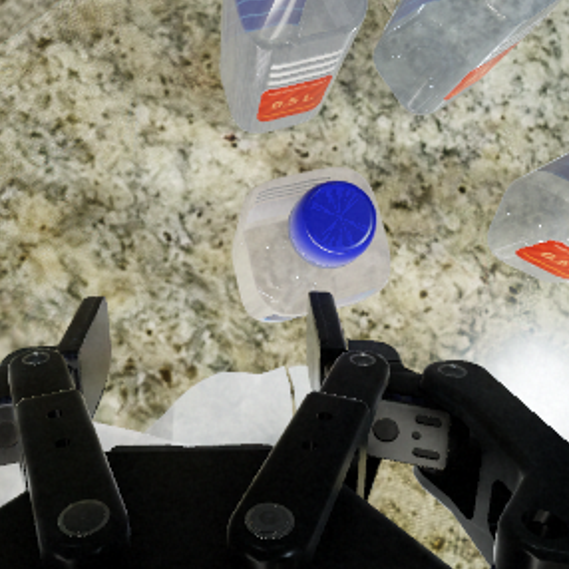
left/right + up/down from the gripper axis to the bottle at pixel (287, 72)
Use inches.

It's 1.2 inches right and 2.5 inches up.

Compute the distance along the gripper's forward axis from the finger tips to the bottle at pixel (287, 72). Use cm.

The bottle at pixel (287, 72): 15.8 centimetres.

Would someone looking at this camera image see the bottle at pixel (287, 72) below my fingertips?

No.

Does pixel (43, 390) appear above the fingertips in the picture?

No.

